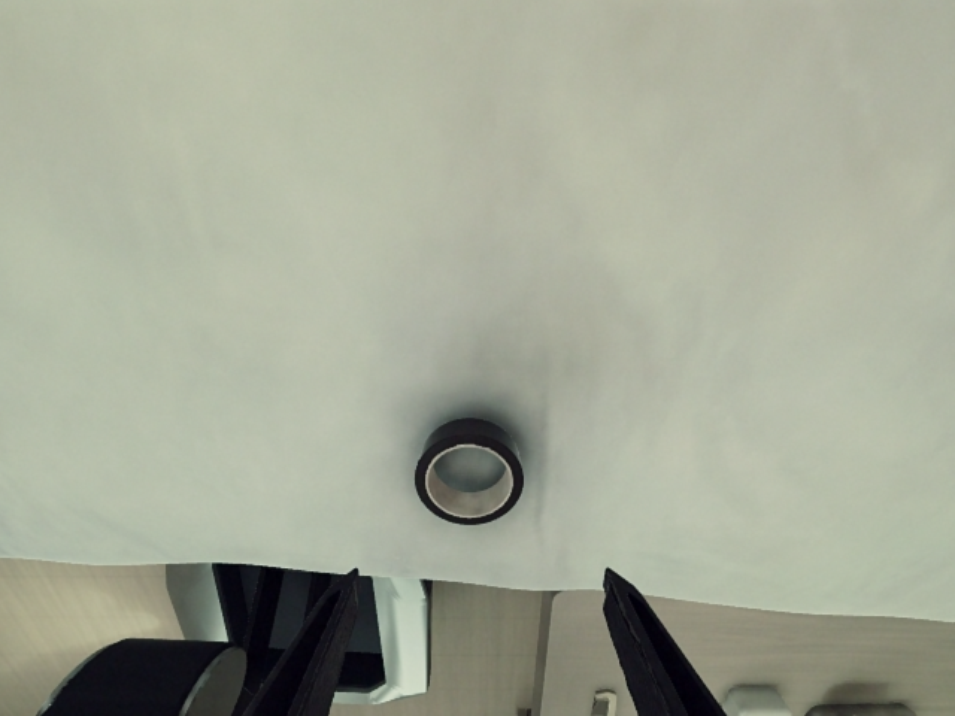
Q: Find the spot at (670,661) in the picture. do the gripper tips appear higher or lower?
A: Higher.
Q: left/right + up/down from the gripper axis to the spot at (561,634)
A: 3.2 inches to the right, then 9.7 inches down.
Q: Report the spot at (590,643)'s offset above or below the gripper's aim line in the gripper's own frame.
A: 10.2 inches down.
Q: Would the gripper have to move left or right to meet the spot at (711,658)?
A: Right.
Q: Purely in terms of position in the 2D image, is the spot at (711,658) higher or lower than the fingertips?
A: Lower.
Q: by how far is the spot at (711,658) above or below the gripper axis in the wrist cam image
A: 11.1 inches down.
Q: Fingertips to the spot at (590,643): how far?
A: 12.0 inches.
